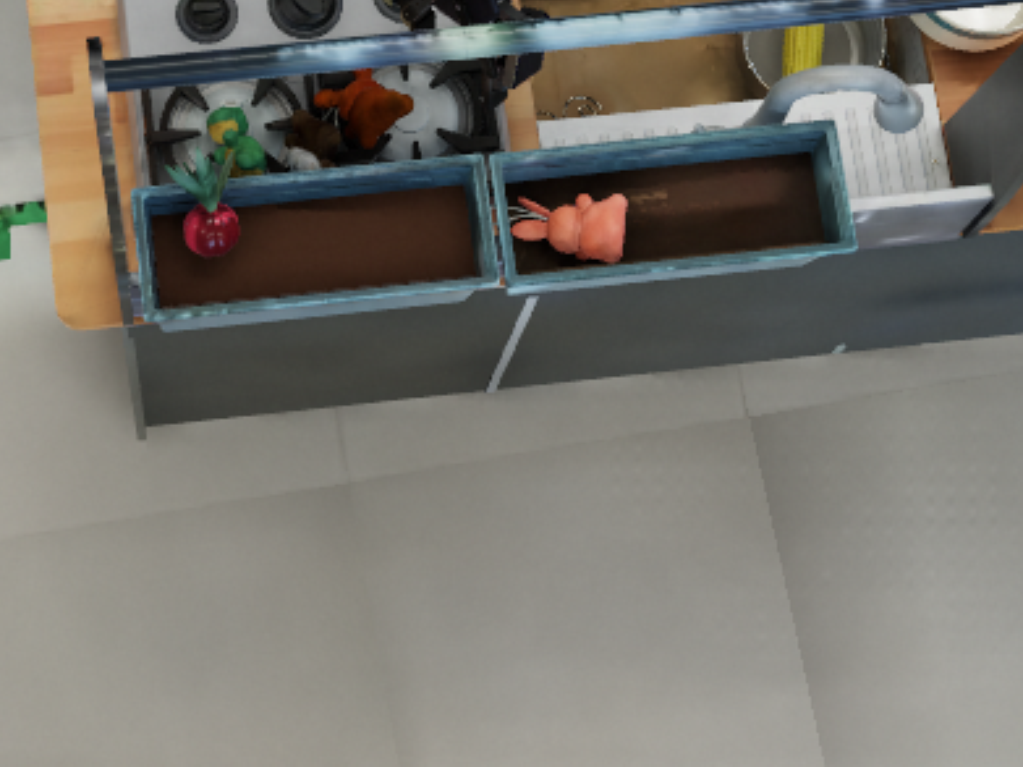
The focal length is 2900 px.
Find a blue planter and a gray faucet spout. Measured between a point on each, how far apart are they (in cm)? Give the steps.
Blue planter: at (396, 252), depth ≈ 215.4 cm
Gray faucet spout: at (906, 113), depth ≈ 217.6 cm
Gap across the image ≈ 39.7 cm
Depth gap = 217.6 - 215.4 = 2.2 cm
Distance = sqrt(gap across the image^2 + depth gap^2) = sqrt(39.7^2 + 2.2^2) = 39.8 cm
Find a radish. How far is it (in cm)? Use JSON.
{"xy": [210, 234], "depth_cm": 211.3}
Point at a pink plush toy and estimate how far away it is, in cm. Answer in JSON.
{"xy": [597, 229], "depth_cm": 213.6}
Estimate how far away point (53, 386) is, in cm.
283.4
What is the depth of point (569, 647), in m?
2.779
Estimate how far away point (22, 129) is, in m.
2.909
